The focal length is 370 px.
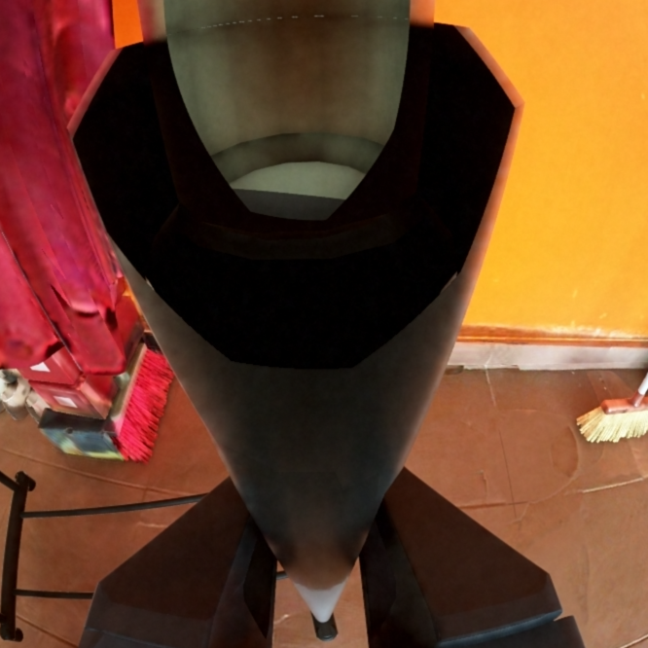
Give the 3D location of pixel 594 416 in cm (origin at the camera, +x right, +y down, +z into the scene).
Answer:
(66.2, 22.6, 72.2)

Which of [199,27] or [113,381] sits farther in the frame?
[113,381]

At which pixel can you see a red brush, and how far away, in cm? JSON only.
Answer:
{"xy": [145, 360], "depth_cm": 84.4}

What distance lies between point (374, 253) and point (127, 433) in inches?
33.97

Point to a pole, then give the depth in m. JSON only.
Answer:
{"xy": [324, 199], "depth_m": 0.024}

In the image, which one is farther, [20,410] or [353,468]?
[20,410]

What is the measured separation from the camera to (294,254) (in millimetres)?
19

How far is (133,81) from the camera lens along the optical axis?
20 mm

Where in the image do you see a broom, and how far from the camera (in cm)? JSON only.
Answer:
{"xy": [633, 415], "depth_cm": 69.1}

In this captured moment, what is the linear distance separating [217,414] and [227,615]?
0.041m

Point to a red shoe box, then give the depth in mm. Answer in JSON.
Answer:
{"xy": [94, 399], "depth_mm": 651}

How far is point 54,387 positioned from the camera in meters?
0.611

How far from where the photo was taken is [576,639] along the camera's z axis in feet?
0.093

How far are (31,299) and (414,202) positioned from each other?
16.84 inches

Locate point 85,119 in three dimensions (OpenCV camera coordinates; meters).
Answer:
(-0.014, -0.012, 0.017)

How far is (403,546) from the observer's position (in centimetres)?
4.8

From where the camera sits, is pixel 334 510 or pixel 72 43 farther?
pixel 72 43

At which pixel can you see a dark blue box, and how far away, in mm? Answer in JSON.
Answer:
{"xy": [78, 427], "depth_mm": 678}

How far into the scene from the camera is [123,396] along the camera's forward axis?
29.02 inches

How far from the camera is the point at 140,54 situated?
0.058 ft

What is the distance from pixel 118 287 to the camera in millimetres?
773

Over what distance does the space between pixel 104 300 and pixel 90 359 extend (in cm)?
6.6
